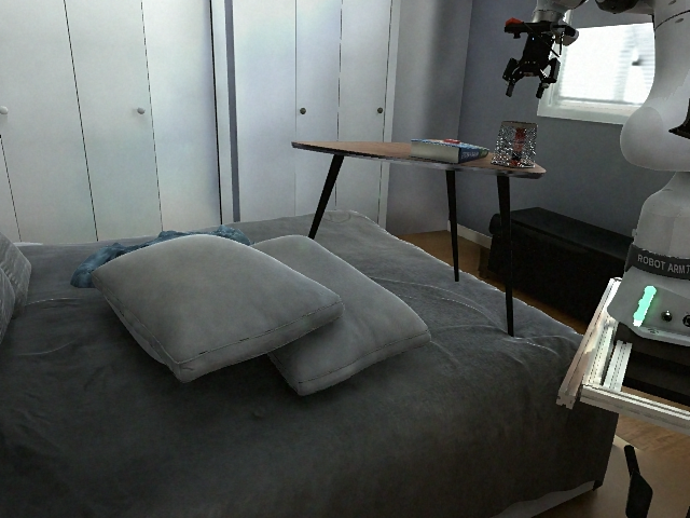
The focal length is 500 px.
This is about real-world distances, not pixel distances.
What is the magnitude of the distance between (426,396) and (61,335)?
3.138ft

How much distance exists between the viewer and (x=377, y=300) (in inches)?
47.94

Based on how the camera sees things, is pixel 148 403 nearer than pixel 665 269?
No

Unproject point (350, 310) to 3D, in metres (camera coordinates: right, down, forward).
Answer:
(0.014, 0.121, 1.179)

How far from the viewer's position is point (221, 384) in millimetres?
1145

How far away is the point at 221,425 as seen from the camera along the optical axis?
1.031 m

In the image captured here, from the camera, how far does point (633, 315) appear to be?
0.893m

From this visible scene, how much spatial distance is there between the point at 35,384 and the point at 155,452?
0.377 metres

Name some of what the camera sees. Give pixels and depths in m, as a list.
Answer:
- blue colourful book (442, 149): 1.423 m
- mesh pencil holder (515, 124): 1.388 m

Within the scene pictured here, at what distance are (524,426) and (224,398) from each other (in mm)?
739

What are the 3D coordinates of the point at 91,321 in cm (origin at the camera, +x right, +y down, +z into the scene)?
(-71.3, 17.4, 139.8)

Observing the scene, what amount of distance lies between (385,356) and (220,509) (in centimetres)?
47.3

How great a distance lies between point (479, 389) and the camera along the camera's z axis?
122.9 cm

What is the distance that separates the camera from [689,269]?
2.762ft

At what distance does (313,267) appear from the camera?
4.561 ft

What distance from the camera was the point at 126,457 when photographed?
93.4 cm

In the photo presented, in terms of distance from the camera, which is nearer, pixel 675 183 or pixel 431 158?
pixel 675 183

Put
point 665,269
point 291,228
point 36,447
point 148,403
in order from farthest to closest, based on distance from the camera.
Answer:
1. point 291,228
2. point 148,403
3. point 36,447
4. point 665,269
